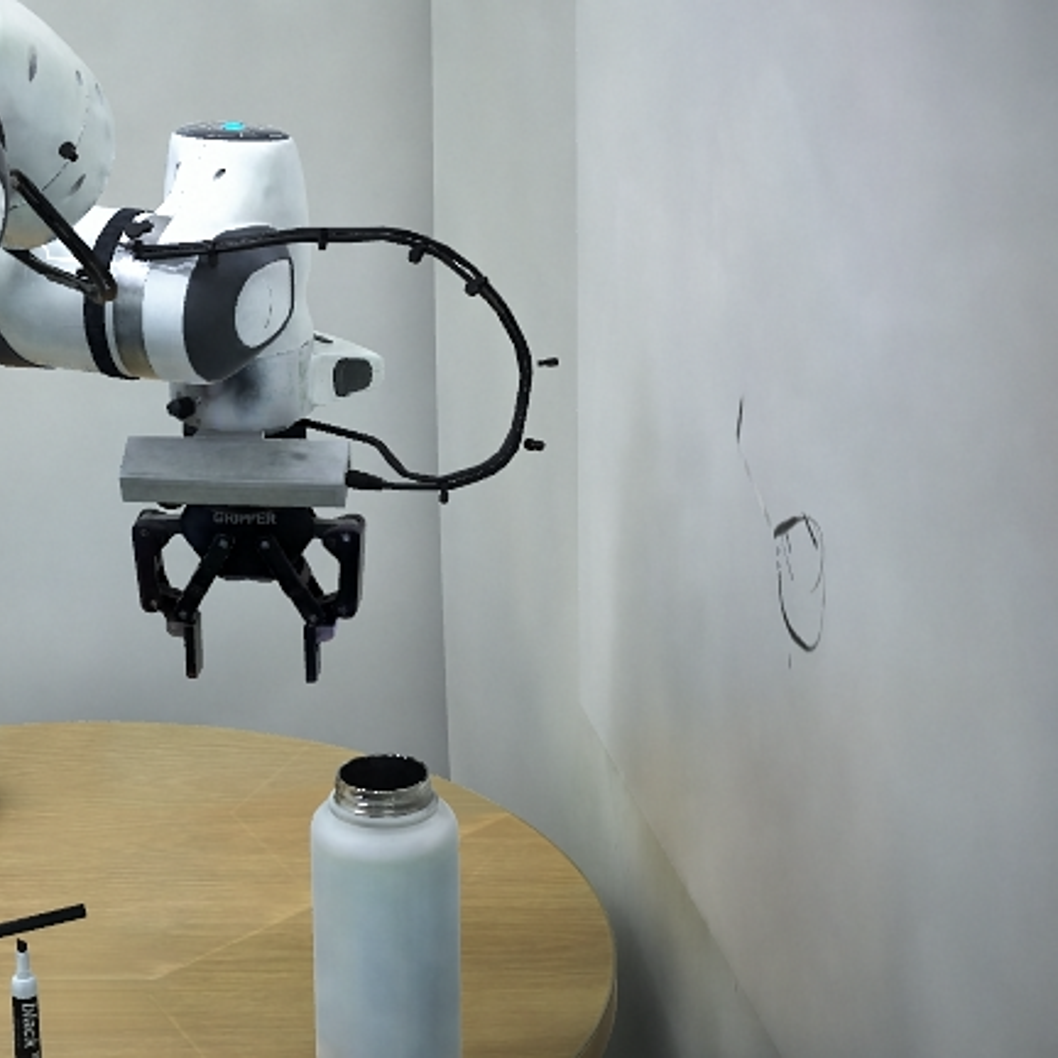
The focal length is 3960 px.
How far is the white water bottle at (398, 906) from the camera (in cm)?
241.4
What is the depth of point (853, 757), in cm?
206.2
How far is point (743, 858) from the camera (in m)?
2.318
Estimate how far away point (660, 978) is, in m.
2.698
